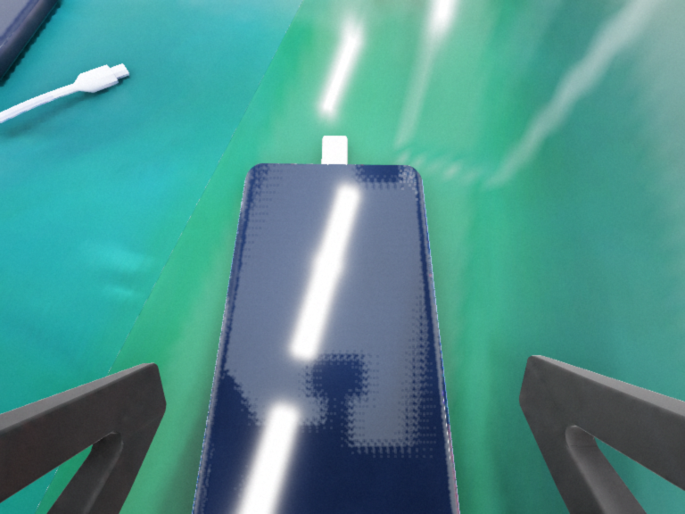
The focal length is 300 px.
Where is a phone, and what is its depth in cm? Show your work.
Position in the image: (321, 263)
Edge pixels: (222, 324), (438, 324)
Size in the image = 438 - 222 = 216 px
Real size ≈ 7.2 cm
Depth = focal length · real size / size in the image = 300 · 7.2 / 216 = 10.0 cm
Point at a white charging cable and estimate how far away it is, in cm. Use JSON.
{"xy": [94, 81], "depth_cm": 14.6}
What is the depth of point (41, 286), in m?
0.11
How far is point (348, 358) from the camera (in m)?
0.10
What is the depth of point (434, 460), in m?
0.09
